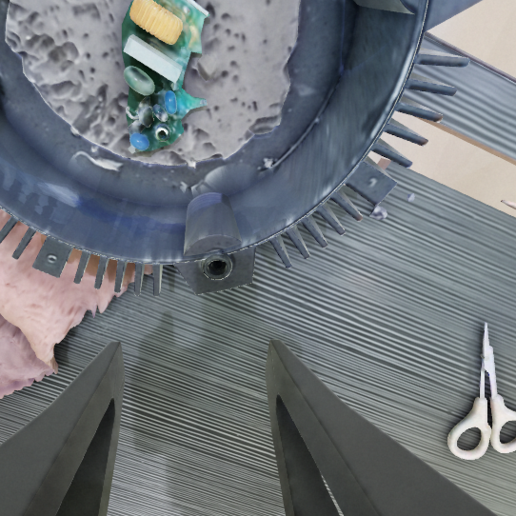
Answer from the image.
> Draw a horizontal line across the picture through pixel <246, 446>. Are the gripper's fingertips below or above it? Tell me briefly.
The gripper's fingertips appear above pixel <246, 446> in the picture.
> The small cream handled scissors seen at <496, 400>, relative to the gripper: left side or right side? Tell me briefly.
Right!
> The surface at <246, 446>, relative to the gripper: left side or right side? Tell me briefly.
Right!
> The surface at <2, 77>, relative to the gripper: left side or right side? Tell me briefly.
Left!
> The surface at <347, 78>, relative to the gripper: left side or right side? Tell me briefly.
Right!
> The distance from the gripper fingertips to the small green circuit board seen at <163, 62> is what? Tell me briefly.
Looks like 9.5cm.
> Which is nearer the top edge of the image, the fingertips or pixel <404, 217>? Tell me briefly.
Pixel <404, 217> is nearer the top of the image than the fingertips.
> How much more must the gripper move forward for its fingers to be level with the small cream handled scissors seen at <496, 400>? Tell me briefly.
5.7cm forward.
